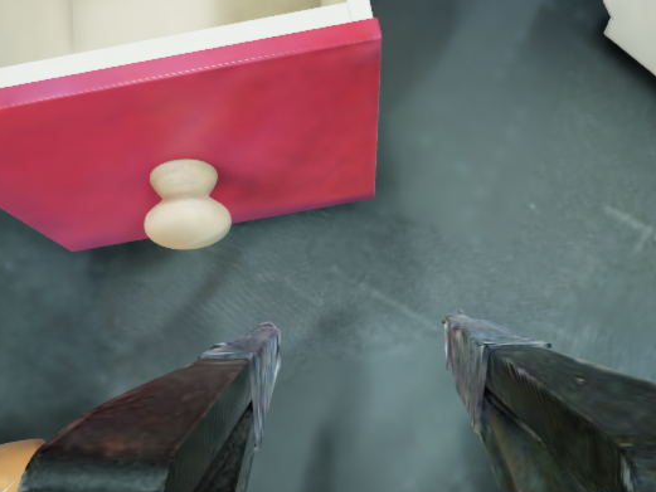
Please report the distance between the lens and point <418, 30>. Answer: The distance between the camera and point <418, 30> comes out to 243 mm.
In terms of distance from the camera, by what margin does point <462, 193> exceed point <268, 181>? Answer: In this image, point <462, 193> is behind point <268, 181> by roughly 38 mm.
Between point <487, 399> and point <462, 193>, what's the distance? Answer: The segment joining point <487, 399> and point <462, 193> has a length of 108 mm.
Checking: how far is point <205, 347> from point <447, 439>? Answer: From point <205, 347> to point <447, 439> it is 91 mm.
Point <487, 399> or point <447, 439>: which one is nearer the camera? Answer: Looking at point <487, 399> and point <447, 439>, the camera sits closer to point <487, 399>.
